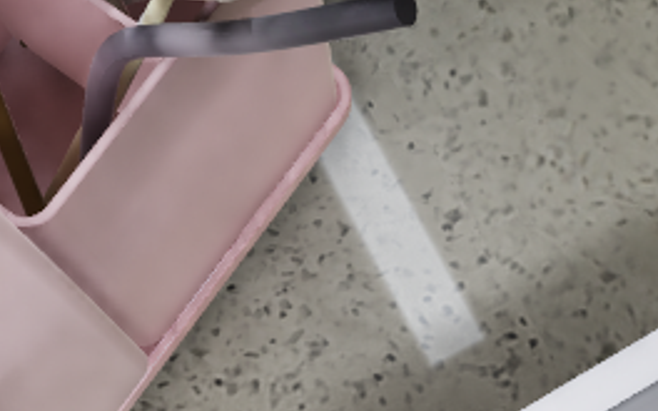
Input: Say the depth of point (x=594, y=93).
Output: 21.0 in.
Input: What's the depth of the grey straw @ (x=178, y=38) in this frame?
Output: 14.0 in.
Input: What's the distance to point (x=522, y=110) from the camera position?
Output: 21.0 in.
